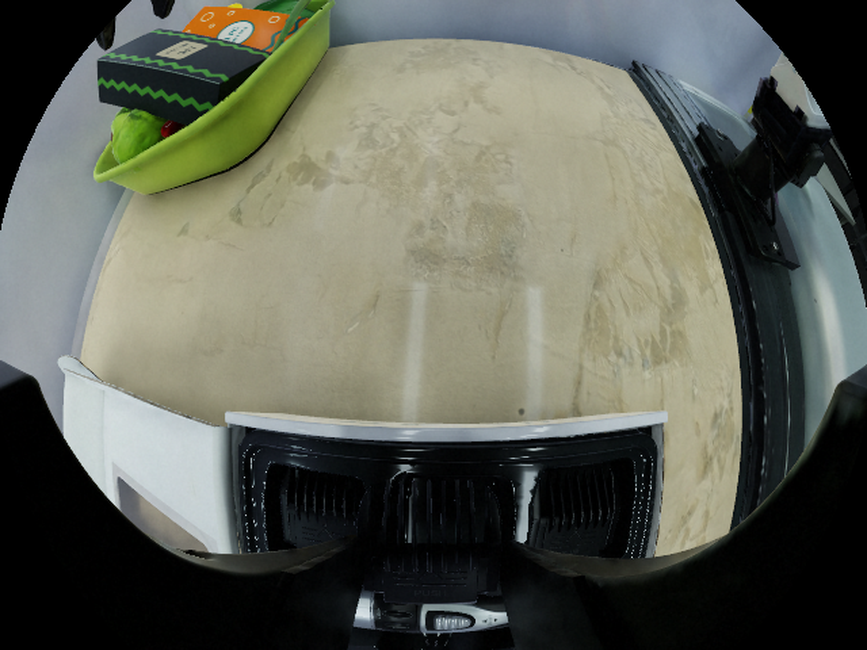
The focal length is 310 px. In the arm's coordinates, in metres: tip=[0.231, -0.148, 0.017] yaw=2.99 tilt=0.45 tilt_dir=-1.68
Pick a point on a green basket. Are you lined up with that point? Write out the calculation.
Green basket: pixel (248, 126)
Going straight down, the gripper lands at: (432, 506)
Offset right in the image ~ -0.169 m
Offset up in the image ~ 0.278 m
Image right, in the arm's axes = (cos(yaw), sin(yaw)) = (cos(2.99), sin(2.99)) = (-0.989, 0.151)
Image up, in the arm's axes = (-sin(yaw), cos(yaw)) = (-0.151, -0.989)
Move = offset right * image right + offset up * image up = -0.169 * (-0.989, 0.151) + 0.278 * (-0.151, -0.989) = (0.125, -0.300) m
Goal = tip + move = (0.231, -0.148) + (0.125, -0.300) = (0.356, -0.448) m
Distance to move = sqrt(0.125**2 + (-0.300)**2) = 0.325 m
Lined up (within 0.02 m)? 0.325 >= 0.02, so no
